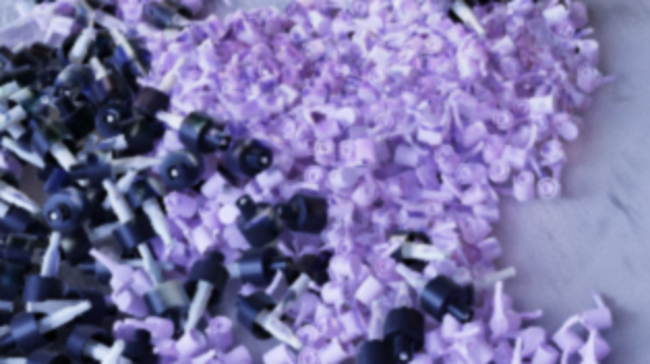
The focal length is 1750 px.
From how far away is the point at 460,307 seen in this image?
4.120ft

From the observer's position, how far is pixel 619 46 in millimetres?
1492

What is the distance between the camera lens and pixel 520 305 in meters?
1.31

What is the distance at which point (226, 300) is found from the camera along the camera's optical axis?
1.32m

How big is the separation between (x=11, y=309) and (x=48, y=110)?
0.18 m

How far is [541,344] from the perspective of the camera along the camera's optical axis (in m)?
1.26

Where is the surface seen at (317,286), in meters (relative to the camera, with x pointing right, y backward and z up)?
(-0.005, -1.292, -0.077)

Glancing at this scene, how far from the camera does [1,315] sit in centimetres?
130.0

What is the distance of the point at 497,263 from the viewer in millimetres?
1336

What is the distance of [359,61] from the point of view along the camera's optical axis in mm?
1467

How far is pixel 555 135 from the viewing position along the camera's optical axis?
4.597 ft

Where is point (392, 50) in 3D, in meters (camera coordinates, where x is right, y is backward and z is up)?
(0.056, -1.450, 0.109)

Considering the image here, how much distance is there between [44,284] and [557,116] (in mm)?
426

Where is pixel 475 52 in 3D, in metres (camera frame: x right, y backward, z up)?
(0.121, -1.408, 0.104)
